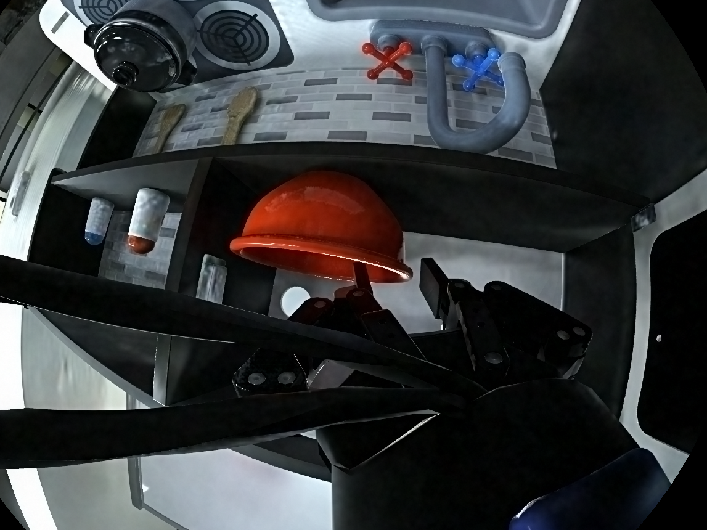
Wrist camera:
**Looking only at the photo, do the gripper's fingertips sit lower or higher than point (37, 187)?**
In the photo, the gripper's fingertips appear lower than point (37, 187).

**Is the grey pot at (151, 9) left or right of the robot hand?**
Looks like left.

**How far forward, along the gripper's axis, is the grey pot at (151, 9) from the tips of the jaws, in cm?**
About 8.8 cm along the axis.

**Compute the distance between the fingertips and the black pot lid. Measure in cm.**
Estimated at 32.2 cm.

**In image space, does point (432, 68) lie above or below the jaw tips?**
Point (432, 68) appears above the jaw tips in the frame.

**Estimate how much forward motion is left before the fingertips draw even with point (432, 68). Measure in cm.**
Point (432, 68) is 8.7 cm ahead.

